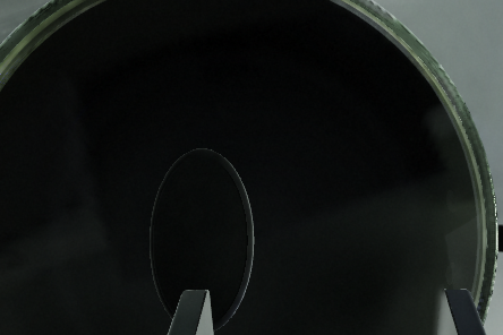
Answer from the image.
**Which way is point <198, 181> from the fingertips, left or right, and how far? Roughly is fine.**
Just about 4 cm to the left.

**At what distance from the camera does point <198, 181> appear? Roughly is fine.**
Depth: 24 cm.

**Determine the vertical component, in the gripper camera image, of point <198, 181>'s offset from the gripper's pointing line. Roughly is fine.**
1 cm up in the tool frame.

